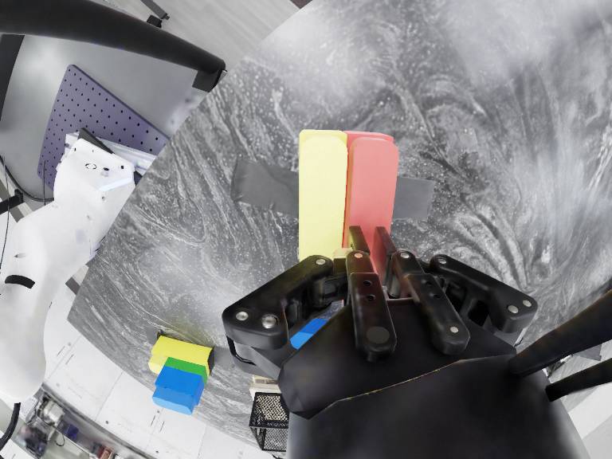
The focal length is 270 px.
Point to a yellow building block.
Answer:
[323,184]

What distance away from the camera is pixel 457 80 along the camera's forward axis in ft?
0.756

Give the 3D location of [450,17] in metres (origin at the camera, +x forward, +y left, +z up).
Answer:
(0.201, -0.154, 0.226)

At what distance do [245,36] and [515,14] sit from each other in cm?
115.1

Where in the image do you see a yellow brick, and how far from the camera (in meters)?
(193, 355), 0.370 meters

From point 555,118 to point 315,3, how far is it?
0.327m

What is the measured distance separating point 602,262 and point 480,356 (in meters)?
0.587

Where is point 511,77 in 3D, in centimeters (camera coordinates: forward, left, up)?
(22.0, -23.8, 17.6)

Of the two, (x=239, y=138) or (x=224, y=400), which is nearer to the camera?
(x=239, y=138)

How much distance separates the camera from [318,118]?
0.842 ft

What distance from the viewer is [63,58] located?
1.166 ft

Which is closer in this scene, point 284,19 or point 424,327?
point 424,327

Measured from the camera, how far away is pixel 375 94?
0.244m

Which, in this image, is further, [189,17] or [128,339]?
[189,17]

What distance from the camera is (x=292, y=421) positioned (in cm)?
5.7

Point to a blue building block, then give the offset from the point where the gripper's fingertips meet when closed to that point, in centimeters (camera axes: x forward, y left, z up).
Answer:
(181,394), offset (13.0, 21.1, -22.1)

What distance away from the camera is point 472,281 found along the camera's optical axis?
0.347 ft

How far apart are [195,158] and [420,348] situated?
27.9 cm

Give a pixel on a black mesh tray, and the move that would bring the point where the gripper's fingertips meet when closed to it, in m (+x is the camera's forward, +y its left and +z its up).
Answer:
[254, 404], offset (0.150, 0.110, -0.238)

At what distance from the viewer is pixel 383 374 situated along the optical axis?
0.068 meters

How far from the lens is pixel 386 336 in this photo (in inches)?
2.91
